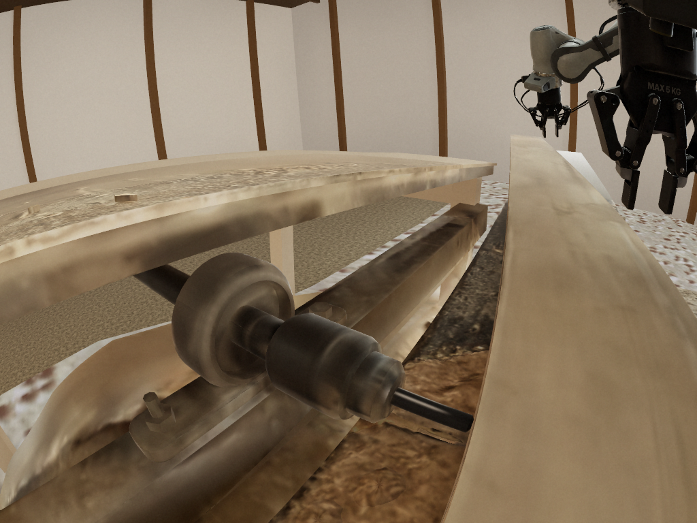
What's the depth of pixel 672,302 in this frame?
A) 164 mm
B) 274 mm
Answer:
A) 164 mm
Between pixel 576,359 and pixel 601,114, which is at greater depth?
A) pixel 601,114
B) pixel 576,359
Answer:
A) pixel 601,114
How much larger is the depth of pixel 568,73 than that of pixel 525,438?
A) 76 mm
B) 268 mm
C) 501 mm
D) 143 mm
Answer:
C) 501 mm
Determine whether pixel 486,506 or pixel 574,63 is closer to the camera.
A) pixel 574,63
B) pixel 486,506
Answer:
B) pixel 486,506
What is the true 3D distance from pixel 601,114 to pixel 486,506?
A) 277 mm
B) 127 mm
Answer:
A) 277 mm
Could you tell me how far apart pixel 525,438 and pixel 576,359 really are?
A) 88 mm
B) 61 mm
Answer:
B) 61 mm
